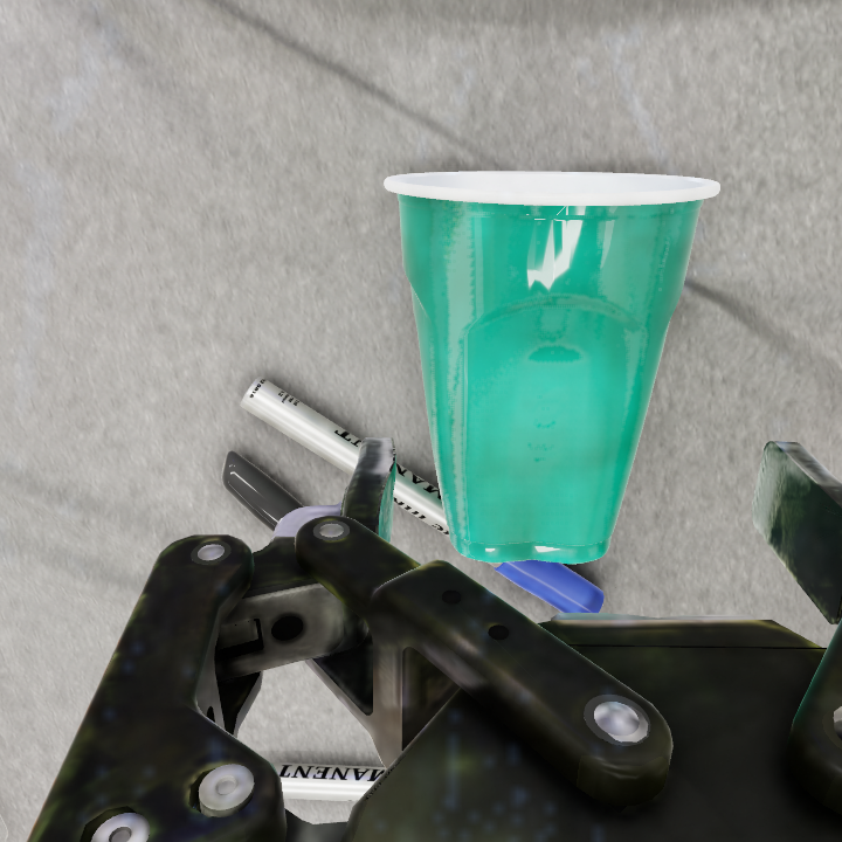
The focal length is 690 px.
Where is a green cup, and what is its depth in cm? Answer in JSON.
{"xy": [523, 478], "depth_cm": 21.7}
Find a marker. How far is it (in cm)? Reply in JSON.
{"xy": [304, 432], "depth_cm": 26.3}
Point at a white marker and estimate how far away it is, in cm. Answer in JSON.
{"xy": [260, 495], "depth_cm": 26.8}
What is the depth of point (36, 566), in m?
0.289
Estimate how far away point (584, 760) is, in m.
0.070
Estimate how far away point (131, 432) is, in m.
0.279
